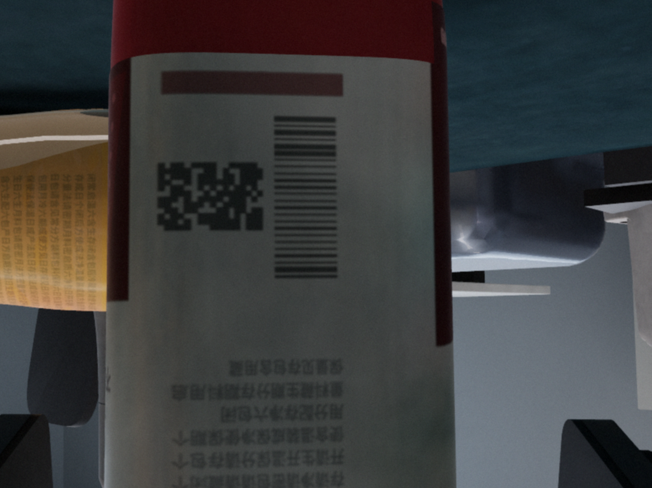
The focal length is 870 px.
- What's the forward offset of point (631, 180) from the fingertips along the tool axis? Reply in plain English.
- Roughly 33.4 cm.
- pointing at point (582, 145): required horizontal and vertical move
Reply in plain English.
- 11.4 cm right and 3.5 cm up, roughly.
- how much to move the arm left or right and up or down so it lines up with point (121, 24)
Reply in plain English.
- Approximately 3.1 cm left and 7.3 cm up.
